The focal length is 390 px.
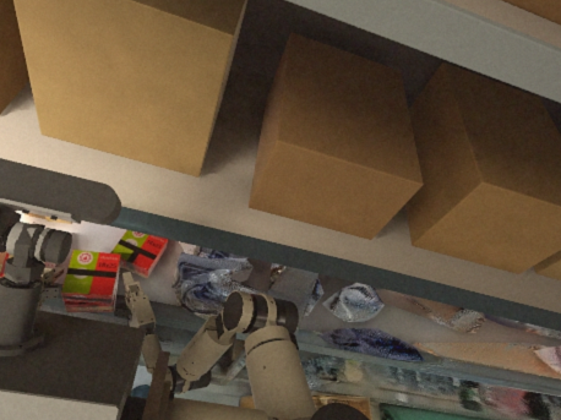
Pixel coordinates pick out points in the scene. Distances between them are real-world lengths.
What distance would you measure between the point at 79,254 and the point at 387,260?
0.777 m

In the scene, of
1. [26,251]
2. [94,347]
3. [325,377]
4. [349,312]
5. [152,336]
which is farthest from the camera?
[325,377]

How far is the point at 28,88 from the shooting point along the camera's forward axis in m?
0.806

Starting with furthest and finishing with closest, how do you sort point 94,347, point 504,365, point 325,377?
point 325,377, point 504,365, point 94,347

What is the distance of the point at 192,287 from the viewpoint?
110.6cm

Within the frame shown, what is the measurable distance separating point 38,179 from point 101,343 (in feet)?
0.702

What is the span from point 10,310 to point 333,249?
55.9cm

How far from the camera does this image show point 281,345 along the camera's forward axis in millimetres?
699

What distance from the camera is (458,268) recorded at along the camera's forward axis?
894 mm

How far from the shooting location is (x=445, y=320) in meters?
1.376

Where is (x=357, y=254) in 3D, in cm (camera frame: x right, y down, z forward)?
(16.0, 9.2, 82.6)

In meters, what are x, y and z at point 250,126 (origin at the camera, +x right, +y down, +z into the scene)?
(-0.073, -0.202, 0.952)

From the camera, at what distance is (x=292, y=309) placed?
0.807m

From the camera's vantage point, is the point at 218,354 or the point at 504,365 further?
the point at 504,365

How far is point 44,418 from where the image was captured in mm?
380

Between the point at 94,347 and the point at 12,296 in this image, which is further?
the point at 94,347

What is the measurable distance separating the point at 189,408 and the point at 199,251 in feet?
2.411

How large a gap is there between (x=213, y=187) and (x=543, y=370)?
4.447ft

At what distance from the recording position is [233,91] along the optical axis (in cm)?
101.0

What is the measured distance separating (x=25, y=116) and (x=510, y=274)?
110.7 centimetres

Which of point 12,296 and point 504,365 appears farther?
point 504,365

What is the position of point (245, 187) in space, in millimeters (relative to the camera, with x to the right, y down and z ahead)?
(-74, -47, 835)

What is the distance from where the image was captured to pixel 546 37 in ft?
1.424
